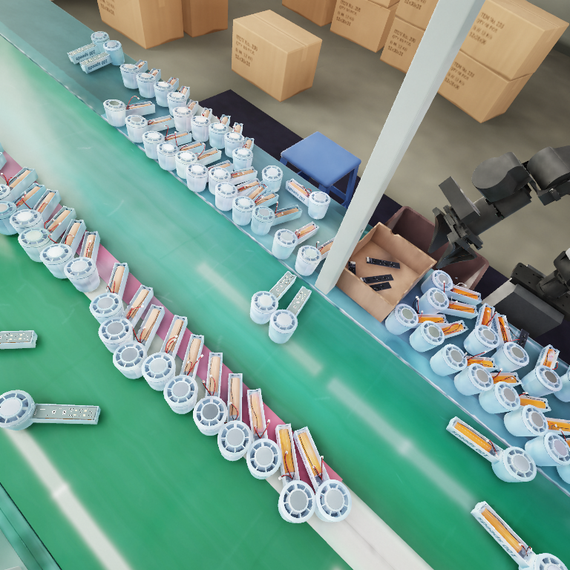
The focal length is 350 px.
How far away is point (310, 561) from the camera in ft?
1.88

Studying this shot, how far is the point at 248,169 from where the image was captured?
1.02 m

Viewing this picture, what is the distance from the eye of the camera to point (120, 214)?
891mm

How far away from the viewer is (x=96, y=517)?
21.99 inches

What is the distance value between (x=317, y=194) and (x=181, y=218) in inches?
14.56

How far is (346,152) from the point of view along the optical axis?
1.71 metres

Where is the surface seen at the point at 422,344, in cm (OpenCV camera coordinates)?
(30.8, 13.4, 78.0)

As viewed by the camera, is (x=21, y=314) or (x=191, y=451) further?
(x=21, y=314)

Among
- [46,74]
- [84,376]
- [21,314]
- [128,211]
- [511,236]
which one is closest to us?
[84,376]

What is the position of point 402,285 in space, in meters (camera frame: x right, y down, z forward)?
(0.306, 0.001, 0.909)

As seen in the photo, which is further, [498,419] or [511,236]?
[511,236]

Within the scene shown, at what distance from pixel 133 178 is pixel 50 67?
0.61 m

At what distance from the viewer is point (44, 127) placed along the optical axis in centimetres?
101.6

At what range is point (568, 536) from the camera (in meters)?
0.66

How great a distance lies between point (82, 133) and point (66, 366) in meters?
0.72

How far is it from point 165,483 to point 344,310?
1.664ft

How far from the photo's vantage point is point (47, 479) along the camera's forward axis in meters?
0.57

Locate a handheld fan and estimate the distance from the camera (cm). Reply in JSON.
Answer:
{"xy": [205, 413], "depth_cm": 60.5}
